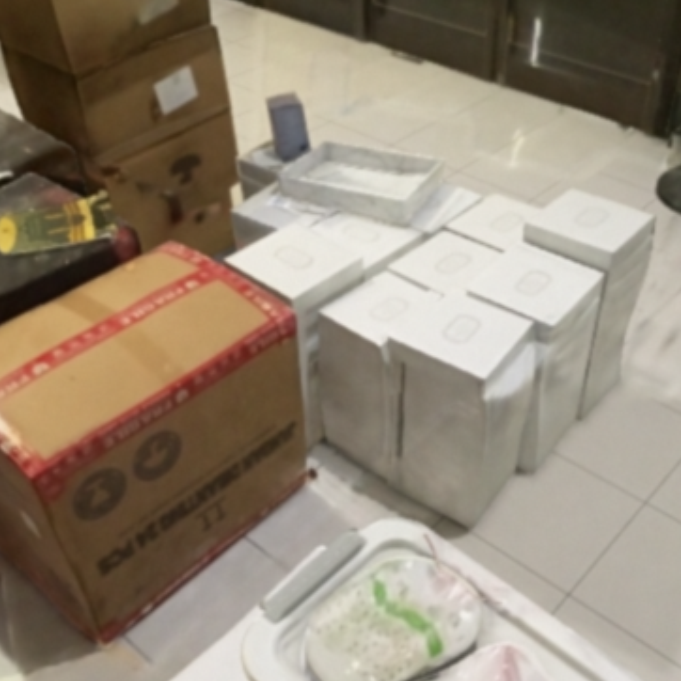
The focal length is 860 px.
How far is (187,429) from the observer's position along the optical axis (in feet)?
4.886

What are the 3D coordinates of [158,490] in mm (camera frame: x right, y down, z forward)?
(-312, 259, 1495)

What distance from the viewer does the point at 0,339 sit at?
155.7 cm

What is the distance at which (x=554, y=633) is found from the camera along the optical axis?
0.540 metres

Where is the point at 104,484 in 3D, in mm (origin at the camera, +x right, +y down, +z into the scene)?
(-376, 232, 1394)

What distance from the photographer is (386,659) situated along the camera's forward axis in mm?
522

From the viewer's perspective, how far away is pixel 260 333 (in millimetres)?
1540

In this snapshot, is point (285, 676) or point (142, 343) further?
point (142, 343)

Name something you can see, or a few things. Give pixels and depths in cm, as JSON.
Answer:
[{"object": "taped carton", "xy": [123, 456], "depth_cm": 140.1}, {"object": "upturned box lid", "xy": [403, 207], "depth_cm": 187.4}, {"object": "green printed packet", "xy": [405, 601], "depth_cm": 55.7}]

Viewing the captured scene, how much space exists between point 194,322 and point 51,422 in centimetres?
31.1

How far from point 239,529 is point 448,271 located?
67.6cm

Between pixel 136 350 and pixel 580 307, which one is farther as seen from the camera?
pixel 580 307

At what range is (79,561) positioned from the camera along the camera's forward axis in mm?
1413

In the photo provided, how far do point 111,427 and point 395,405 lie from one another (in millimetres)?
552

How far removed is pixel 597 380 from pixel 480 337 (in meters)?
0.503

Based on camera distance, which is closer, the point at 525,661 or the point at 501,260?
the point at 525,661

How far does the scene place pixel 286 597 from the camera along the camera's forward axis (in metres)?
0.579

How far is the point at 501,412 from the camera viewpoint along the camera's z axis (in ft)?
5.145
